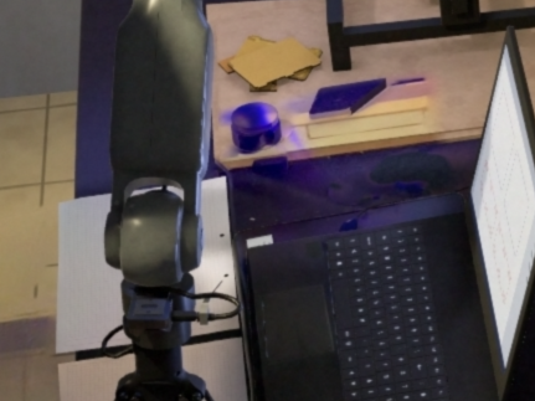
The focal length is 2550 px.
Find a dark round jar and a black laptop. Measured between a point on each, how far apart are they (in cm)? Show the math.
Dark round jar: pixel (250, 118), depth ~ 317.4 cm
Black laptop: pixel (376, 363), depth ~ 278.1 cm
Offset in the image plane ~ 31.8 cm
Depth offset = 317.4 - 278.1 = 39.3 cm
Total distance = sqrt(offset in the image plane**2 + depth offset**2) = sqrt(31.8**2 + 39.3**2) = 50.6 cm
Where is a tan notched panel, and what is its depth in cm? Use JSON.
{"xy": [265, 61], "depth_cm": 331.2}
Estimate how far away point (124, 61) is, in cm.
255.5
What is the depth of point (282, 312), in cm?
288.3
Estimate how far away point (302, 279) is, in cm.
292.3
